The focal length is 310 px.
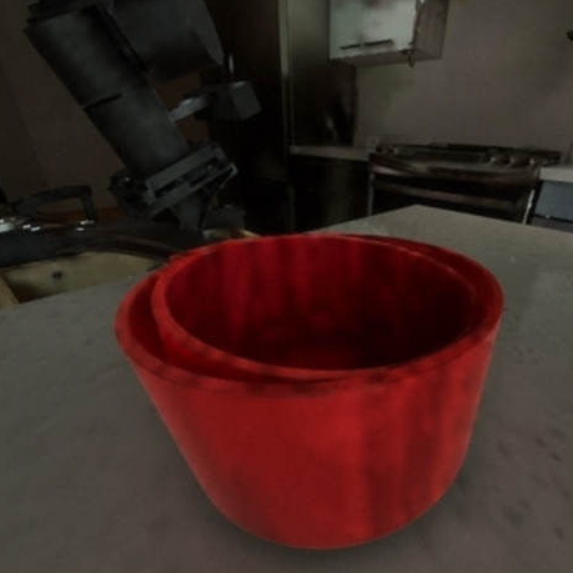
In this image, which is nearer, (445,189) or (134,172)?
(134,172)

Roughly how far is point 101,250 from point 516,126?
2.09 meters

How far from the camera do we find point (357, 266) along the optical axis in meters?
0.09

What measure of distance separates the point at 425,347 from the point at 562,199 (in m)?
1.38

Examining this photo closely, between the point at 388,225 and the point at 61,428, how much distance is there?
9.19 inches

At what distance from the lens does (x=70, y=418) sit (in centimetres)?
9.2

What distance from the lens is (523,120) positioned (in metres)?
1.43

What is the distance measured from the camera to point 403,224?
10.02 inches

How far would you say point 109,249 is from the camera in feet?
0.34

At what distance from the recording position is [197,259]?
0.244 feet

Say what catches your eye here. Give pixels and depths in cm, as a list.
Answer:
- large red measuring cup (371,484): 4.0 cm

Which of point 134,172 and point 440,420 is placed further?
point 134,172

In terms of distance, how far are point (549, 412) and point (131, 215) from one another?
0.36 m

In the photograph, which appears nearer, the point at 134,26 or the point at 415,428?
the point at 415,428

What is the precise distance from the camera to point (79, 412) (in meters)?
0.09

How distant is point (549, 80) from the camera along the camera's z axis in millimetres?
1297

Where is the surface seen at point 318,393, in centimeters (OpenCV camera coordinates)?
(0.4, 1.1, 3.3)

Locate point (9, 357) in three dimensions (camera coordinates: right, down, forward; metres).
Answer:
(-0.079, 0.022, 0.119)
